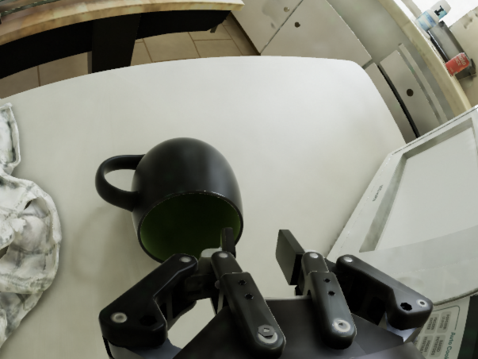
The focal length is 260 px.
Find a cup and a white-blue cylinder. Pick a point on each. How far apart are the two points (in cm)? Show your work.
Cup: at (177, 206), depth: about 30.0 cm
White-blue cylinder: at (429, 16), depth: about 65.5 cm
Offset across the image: about 130.3 cm
Depth offset = 65.5 - 30.0 = 35.5 cm
Distance = sqrt(offset across the image^2 + depth offset^2) = sqrt(130.3^2 + 35.5^2) = 135.0 cm
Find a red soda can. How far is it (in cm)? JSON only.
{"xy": [458, 61], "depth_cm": 62.5}
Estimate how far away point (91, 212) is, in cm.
26.4
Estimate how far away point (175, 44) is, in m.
1.378
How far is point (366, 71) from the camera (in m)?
0.939
